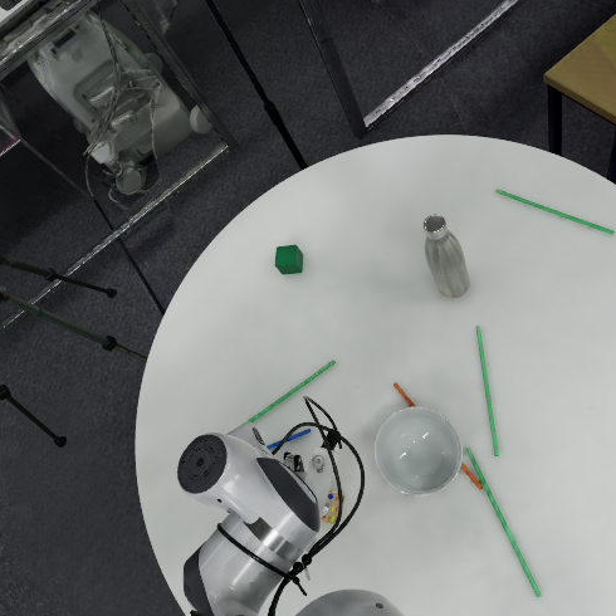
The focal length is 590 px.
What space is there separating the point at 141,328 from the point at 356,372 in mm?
1393

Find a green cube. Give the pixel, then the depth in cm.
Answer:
(288,264), 132.7 cm

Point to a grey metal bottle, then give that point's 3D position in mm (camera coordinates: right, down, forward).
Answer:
[444, 269], at (252, -71, 1093)

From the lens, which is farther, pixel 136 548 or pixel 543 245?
pixel 136 548

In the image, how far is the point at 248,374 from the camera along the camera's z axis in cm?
131.0

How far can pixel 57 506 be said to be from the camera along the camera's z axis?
2.21 metres

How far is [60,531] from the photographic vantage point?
2.16 m

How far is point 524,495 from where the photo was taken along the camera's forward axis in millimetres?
1040

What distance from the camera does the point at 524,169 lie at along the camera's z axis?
50.26 inches

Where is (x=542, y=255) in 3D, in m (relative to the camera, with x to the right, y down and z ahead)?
(0.471, -0.105, 1.190)

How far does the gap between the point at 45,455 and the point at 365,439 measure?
162.3 centimetres

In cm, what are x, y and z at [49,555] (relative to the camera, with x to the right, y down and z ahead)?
(-91.1, 86.9, 213.8)

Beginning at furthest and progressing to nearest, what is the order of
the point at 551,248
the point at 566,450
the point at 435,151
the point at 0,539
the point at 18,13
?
the point at 0,539 > the point at 18,13 > the point at 435,151 > the point at 551,248 > the point at 566,450

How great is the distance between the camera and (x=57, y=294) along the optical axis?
2.62 metres

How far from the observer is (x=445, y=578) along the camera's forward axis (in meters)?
1.03

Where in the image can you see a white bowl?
[407,446]

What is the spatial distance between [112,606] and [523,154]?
1857 mm

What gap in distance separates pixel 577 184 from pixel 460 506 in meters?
0.69

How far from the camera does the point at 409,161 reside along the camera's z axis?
138.4 centimetres

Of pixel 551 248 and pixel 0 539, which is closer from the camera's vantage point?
pixel 551 248
